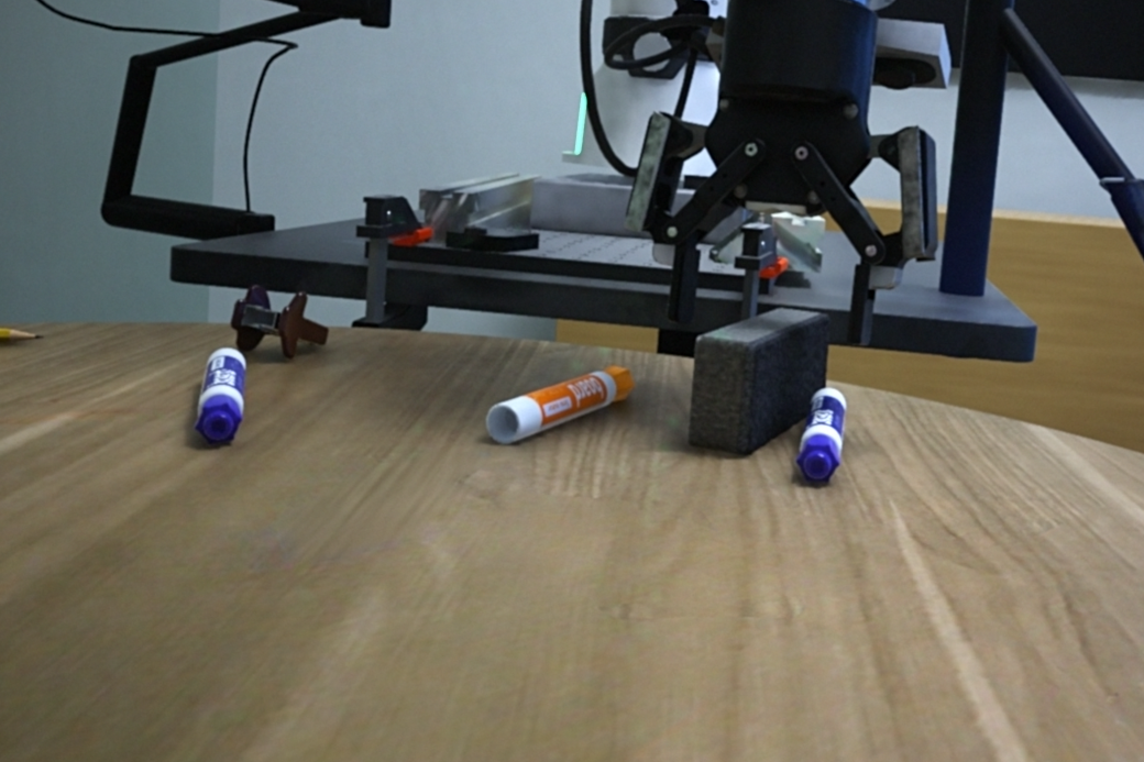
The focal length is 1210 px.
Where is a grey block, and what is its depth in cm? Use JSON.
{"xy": [736, 382], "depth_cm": 53.2}
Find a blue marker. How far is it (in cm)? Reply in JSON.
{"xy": [227, 383], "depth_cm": 52.2}
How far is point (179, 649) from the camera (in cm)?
30.6
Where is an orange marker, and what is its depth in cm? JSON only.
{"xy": [602, 388], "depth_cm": 59.4}
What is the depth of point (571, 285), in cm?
83.9
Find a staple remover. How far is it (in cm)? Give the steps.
Location: (290, 323)
Endpoints: (232, 314), (328, 331)
Size in pixels = √((328 - 232)² + (331 - 314)²) = 97 px
Real size ≈ 5.6 cm
Depth = focal length × real size / size in pixels = 1210 × 5.6 / 97 = 69.9 cm
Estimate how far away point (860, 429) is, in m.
0.604
